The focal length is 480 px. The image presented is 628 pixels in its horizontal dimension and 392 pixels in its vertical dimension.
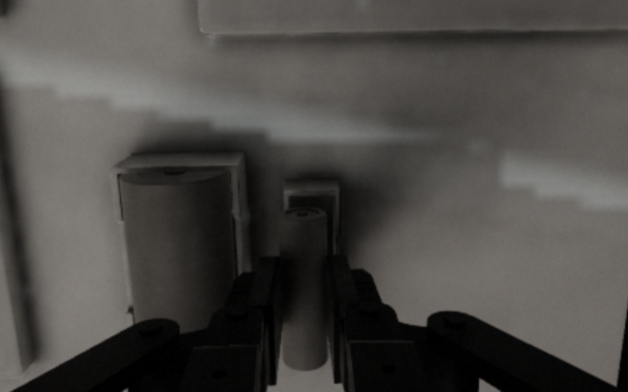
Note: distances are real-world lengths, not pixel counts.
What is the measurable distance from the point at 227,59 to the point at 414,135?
0.068 metres

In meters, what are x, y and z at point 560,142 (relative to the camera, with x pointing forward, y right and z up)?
(0.169, 0.086, 0.019)

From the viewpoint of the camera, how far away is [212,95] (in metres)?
0.160

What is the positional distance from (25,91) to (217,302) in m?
0.094

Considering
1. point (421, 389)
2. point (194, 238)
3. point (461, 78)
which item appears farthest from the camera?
point (461, 78)

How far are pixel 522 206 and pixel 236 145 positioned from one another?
10.5 cm

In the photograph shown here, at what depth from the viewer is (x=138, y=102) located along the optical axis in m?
0.160

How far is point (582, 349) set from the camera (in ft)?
0.632

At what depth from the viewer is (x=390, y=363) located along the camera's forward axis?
3.38 inches

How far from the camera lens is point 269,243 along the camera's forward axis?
0.577 feet

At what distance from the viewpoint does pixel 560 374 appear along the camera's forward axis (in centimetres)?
9.0

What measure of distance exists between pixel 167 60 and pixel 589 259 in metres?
0.167

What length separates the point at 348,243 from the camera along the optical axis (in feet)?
0.581

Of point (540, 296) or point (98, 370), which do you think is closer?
point (98, 370)

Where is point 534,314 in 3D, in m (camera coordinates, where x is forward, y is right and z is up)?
(0.188, 0.084, -0.045)

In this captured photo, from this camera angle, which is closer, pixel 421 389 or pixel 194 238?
pixel 421 389

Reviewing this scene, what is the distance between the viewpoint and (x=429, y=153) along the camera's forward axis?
0.552ft
